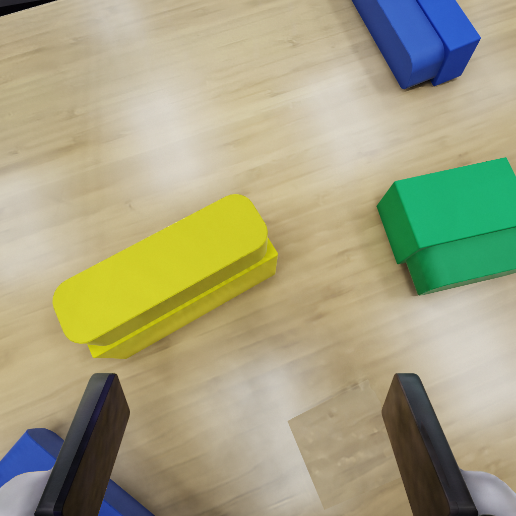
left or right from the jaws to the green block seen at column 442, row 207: right
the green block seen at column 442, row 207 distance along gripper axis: 3.2 inches
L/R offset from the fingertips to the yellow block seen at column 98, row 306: left 2.5 inches
